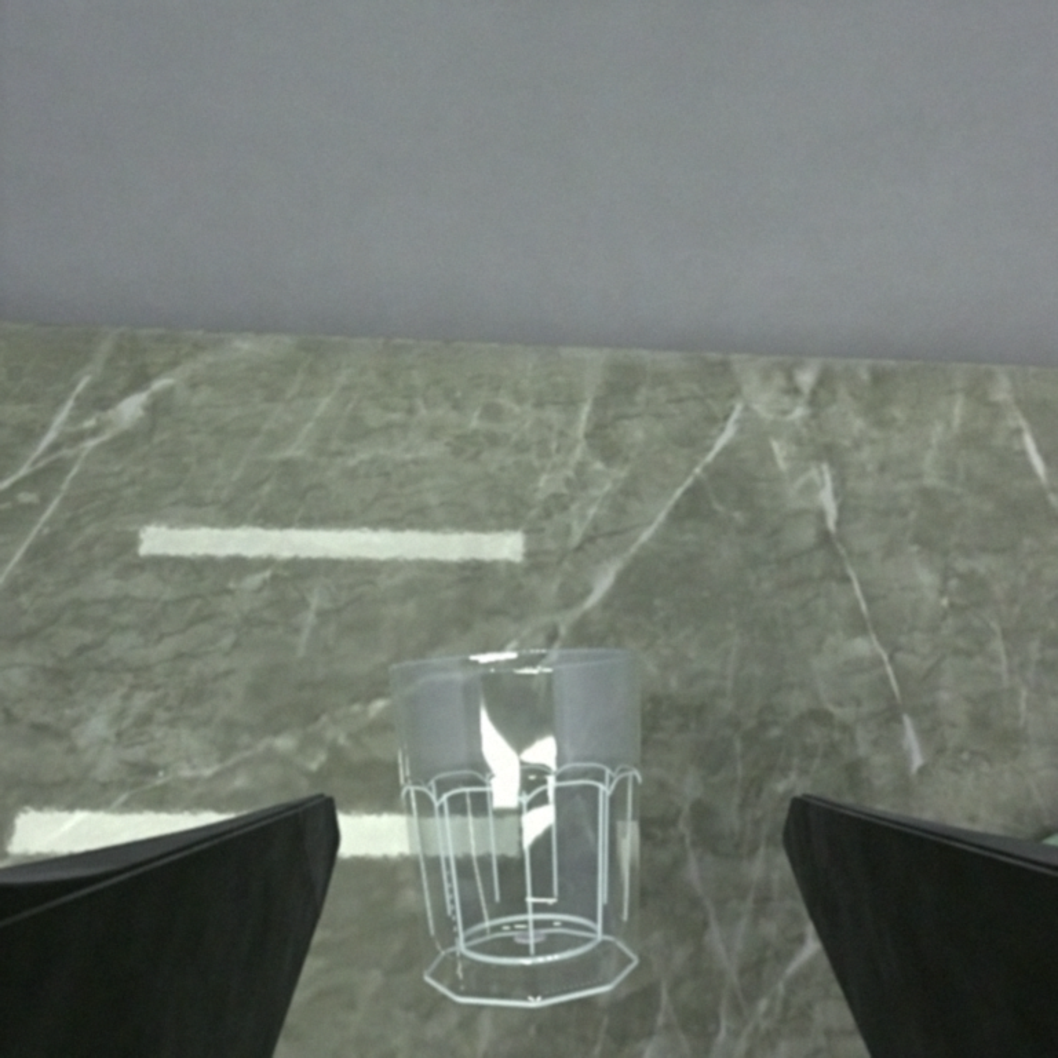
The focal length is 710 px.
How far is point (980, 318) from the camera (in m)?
0.307
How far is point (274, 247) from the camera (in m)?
0.283
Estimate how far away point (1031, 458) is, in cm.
31.8
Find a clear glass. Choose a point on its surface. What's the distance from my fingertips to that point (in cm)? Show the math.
Where the fingertips would meet: at (558, 780), depth ≈ 11.9 cm
Clear glass: at (564, 719), depth ≈ 19.4 cm
Ahead = object depth - fingertip depth = 19.4 - 11.9 = 7.5 cm
Right of the fingertips ≈ 0.5 cm
Down from the fingertips ≈ 1.0 cm
Straight-line distance = sqrt(ahead^2 + right^2 + down^2) = sqrt(7.5^2 + 0.5^2 + 1.0^2) = 7.6 cm
